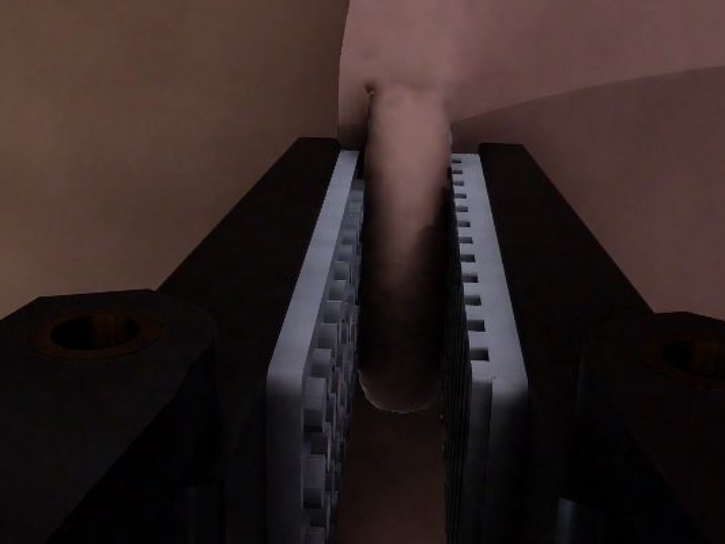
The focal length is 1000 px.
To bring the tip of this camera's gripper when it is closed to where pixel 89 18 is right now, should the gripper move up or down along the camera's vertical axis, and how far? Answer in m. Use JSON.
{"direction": "up", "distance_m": 0.070}

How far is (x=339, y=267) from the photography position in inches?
2.98

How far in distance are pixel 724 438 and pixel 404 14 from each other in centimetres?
7.4

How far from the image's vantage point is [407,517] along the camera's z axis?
0.434 ft

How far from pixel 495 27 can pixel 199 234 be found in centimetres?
20.0

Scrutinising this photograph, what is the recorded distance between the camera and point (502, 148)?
102mm

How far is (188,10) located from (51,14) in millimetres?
41

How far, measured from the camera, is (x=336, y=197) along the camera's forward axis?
87mm

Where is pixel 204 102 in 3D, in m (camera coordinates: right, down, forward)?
(-0.045, -0.048, 0.282)

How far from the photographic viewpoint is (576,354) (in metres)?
0.06

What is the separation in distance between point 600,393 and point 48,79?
0.895 feet

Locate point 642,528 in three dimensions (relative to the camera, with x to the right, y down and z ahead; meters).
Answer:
(0.010, 0.010, 0.037)

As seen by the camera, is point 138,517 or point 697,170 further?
point 697,170

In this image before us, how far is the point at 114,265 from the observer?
1.000 feet

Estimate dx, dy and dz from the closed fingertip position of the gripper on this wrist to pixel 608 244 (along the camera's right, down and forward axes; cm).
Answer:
(2.7, -0.2, 2.4)

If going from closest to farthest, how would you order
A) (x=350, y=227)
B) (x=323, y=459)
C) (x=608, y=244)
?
(x=323, y=459) → (x=350, y=227) → (x=608, y=244)

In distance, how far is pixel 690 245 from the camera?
0.451ft

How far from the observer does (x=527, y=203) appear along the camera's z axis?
0.08 m

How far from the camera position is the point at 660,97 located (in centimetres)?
12.5

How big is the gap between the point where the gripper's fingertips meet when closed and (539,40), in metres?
0.03

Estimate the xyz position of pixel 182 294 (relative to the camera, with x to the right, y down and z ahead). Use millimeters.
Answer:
(-11, 1, 63)

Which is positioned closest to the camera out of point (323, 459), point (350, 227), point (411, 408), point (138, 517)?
point (138, 517)

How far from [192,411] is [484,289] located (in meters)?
0.03

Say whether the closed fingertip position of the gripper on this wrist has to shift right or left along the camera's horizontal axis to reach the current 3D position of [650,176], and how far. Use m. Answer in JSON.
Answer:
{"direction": "right", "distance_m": 0.033}

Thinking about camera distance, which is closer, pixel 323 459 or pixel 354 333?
pixel 323 459
